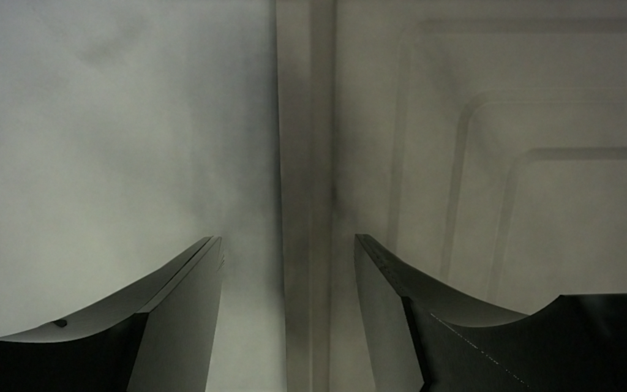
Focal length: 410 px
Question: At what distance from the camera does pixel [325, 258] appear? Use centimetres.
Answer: 16.3 cm

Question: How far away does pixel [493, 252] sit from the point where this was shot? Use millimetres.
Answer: 168 mm

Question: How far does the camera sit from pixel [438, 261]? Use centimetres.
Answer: 16.8 cm

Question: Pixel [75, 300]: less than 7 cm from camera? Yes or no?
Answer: no

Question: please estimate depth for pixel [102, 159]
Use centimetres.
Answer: 15.2 cm

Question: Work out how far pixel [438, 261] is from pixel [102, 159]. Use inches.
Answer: 5.3 in

